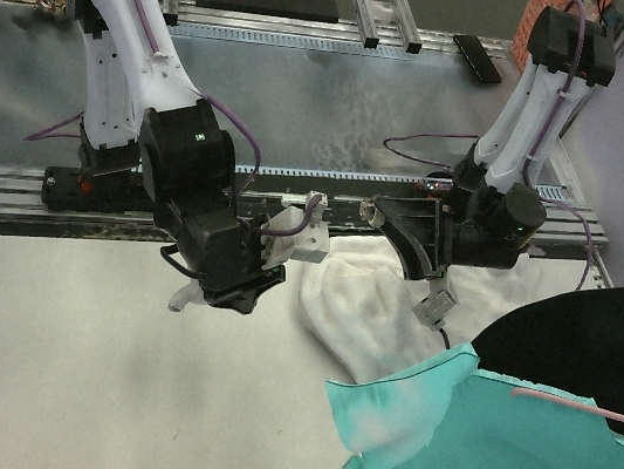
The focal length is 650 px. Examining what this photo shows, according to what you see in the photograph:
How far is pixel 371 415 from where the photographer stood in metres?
0.599

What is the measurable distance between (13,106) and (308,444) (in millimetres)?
756

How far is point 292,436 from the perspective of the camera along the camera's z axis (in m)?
0.877

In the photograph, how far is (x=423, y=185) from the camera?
3.992ft

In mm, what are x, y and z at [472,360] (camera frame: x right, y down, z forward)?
(127, 100, 514)

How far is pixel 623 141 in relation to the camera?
1.230m

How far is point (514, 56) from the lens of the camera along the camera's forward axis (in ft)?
5.000

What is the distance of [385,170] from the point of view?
48.01 inches

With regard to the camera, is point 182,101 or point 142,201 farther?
point 142,201

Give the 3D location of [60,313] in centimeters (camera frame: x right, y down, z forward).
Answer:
(-35.5, 11.1, 90.5)

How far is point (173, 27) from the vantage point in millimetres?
1324

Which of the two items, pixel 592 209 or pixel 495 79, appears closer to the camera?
pixel 592 209

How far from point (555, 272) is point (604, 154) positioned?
28.7 cm

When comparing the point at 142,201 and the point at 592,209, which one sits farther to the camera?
the point at 592,209

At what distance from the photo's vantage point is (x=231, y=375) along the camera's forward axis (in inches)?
35.79

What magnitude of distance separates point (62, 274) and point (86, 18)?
39.3 centimetres

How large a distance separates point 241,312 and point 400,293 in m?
0.263
